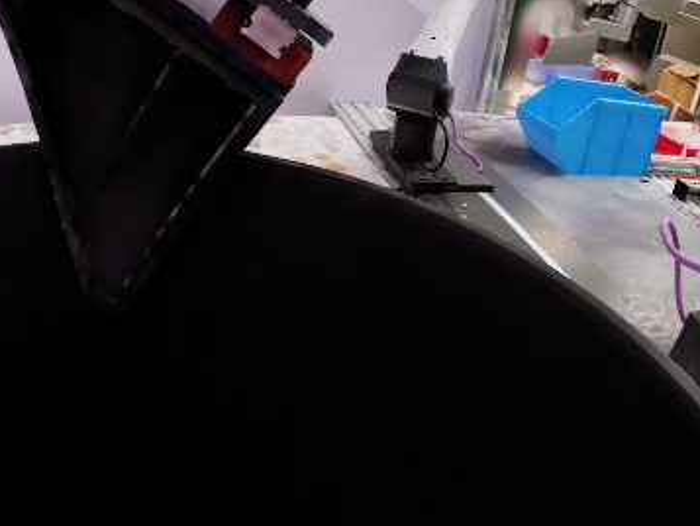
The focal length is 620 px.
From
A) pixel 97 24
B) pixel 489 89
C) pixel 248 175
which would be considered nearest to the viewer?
pixel 97 24

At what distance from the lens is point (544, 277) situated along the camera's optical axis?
0.393 feet

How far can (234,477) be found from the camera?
202mm

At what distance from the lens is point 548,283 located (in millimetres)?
119

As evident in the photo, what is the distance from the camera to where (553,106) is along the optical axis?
1.026 m

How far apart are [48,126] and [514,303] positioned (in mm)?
115

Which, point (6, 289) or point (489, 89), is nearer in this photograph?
point (6, 289)

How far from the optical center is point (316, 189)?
5.88 inches

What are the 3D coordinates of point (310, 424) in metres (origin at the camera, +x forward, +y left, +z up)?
(0.179, 0.012, -0.048)

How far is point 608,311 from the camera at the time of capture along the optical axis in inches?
4.34

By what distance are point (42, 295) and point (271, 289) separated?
6.9 cm

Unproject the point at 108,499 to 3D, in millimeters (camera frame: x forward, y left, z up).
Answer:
(208, 92, -88)

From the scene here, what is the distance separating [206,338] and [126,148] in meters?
0.064

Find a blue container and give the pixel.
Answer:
(565,132)

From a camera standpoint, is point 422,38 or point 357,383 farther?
point 422,38

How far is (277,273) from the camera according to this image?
0.532 feet

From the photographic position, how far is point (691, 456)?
8.9 cm

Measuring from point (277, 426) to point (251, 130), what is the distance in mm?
98
